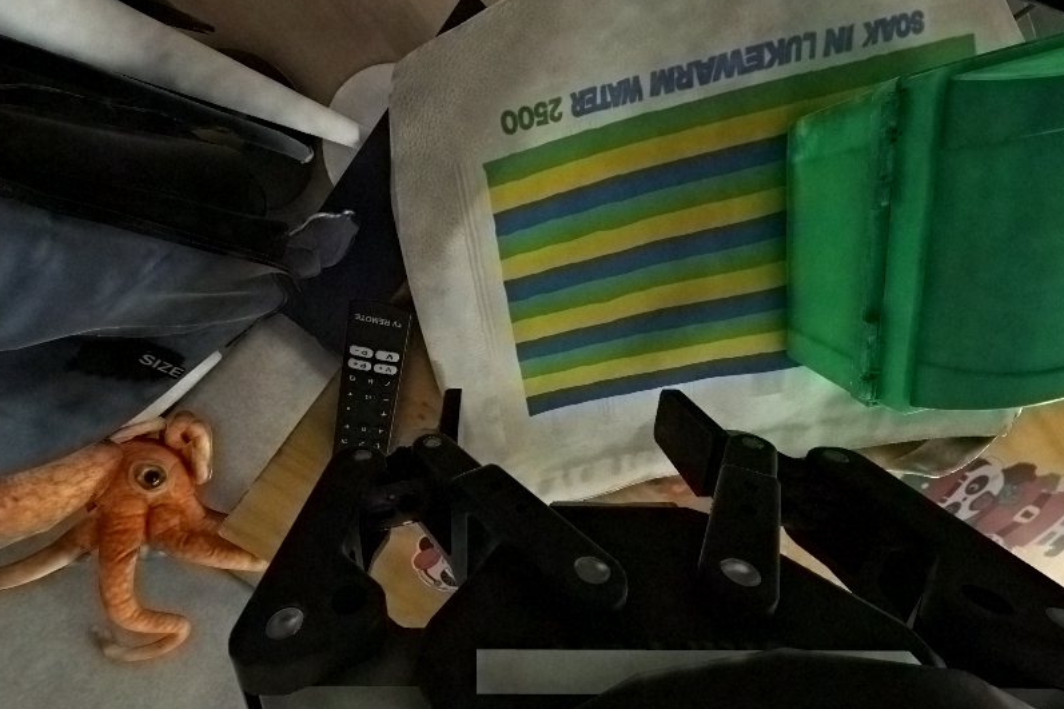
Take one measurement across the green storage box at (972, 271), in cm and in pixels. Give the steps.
Real size ≈ 12.8 cm
Edge pixels: (972, 56), (972, 410)
Size in the image = 410 − 56 = 354 px
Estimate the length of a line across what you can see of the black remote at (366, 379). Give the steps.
Real size ≈ 3.7 cm
Edge pixels: (340, 376), (401, 383)
Size in the image = √((401 − 340)² + (383 − 376)²) = 61 px
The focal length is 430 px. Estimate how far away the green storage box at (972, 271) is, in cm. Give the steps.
Depth = focal length × real size ÷ size in the image = 430 × 12.8 ÷ 354 = 15.5 cm
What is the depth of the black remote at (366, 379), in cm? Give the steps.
Depth = focal length × real size ÷ size in the image = 430 × 3.7 ÷ 61 = 26.1 cm
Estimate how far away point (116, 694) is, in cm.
77.4
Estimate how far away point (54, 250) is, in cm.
17.9
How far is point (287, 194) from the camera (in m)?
1.083
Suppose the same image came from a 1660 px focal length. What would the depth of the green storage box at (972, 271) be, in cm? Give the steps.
Depth = focal length × real size ÷ size in the image = 1660 × 12.8 ÷ 354 = 60.0 cm
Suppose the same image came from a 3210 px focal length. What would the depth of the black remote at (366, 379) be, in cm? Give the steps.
Depth = focal length × real size ÷ size in the image = 3210 × 3.7 ÷ 61 = 194.7 cm
